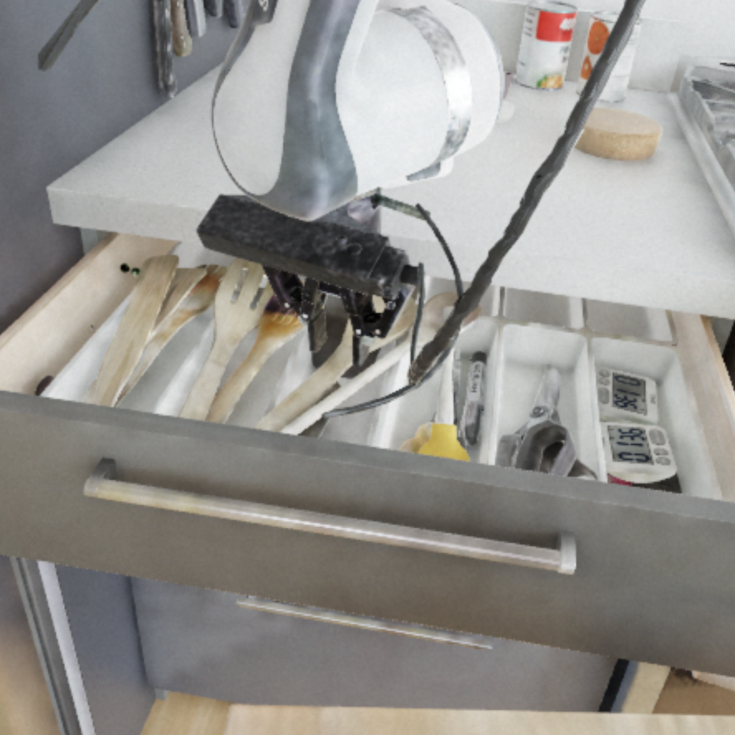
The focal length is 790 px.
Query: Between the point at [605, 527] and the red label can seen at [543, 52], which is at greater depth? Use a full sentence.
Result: Seen from the camera, of the point at [605, 527] and the red label can seen at [543, 52] the further one is the red label can seen at [543, 52].
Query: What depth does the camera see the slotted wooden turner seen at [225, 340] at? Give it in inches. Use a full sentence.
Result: The range from the camera to the slotted wooden turner seen at [225, 340] is 30.5 inches.
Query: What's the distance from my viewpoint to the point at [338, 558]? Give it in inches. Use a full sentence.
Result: The point at [338, 558] sits 23.3 inches from the camera.
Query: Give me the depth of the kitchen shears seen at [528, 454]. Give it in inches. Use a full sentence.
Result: The camera's distance to the kitchen shears seen at [528, 454] comes out to 25.8 inches.
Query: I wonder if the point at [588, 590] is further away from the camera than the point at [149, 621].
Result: no
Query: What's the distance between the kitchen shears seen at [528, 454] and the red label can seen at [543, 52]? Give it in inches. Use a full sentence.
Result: The kitchen shears seen at [528, 454] and the red label can seen at [543, 52] sit about 28.3 inches from each other.
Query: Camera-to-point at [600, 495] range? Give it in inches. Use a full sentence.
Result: Measured from the camera, the point at [600, 495] is 20.4 inches away.
